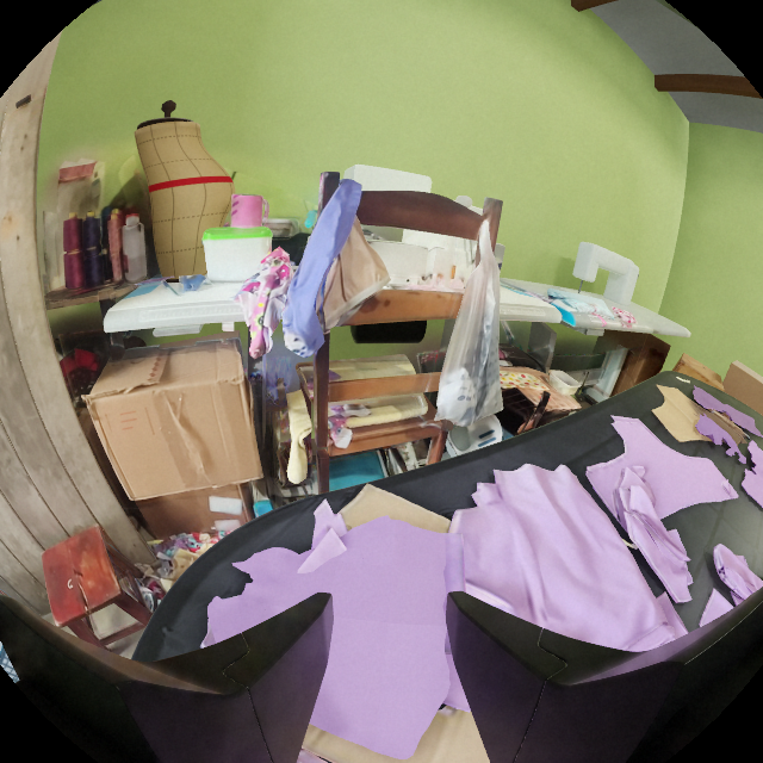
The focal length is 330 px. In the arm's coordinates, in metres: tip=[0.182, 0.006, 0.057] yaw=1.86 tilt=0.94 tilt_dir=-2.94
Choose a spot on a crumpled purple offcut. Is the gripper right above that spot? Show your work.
Crumpled purple offcut: pixel (637, 503)
Where the gripper would land: (363, 670)
Gap right in the picture ≈ 0.264 m
Gap up in the picture ≈ 0.116 m
Picture right, in the arm's axes = (cos(yaw), sin(yaw)) = (cos(1.86), sin(1.86)) = (-0.285, 0.958)
Picture up, in the arm's axes = (-sin(yaw), cos(yaw)) = (-0.958, -0.285)
Move = gap right · picture right + gap up · picture up = 0.264 · (-0.285, 0.958) + 0.116 · (-0.958, -0.285) = (-0.186, 0.220) m
Target = tip + move = (0.182, 0.006) + (-0.186, 0.220) = (-0.004, 0.226) m
Length of the move = √((-0.186)² + 0.220²) = 0.288 m
Lined up (within 0.02 m)? 0.288 ≥ 0.02, so no
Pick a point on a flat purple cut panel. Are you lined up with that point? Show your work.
Flat purple cut panel: pixel (670, 477)
Where the gripper would land: (363, 670)
Gap right in the picture ≈ 0.395 m
Gap up in the picture ≈ 0.167 m
Picture right, in the arm's axes = (cos(yaw), sin(yaw)) = (cos(1.86), sin(1.86)) = (-0.285, 0.958)
Picture up, in the arm's axes = (-sin(yaw), cos(yaw)) = (-0.958, -0.285)
Move = gap right · picture right + gap up · picture up = 0.395 · (-0.285, 0.958) + 0.167 · (-0.958, -0.285) = (-0.273, 0.331) m
Target = tip + move = (0.182, 0.006) + (-0.273, 0.331) = (-0.091, 0.337) m
Length of the move = √((-0.273)² + 0.331²) = 0.429 m
Lined up (within 0.02 m)? 0.429 ≥ 0.02, so no
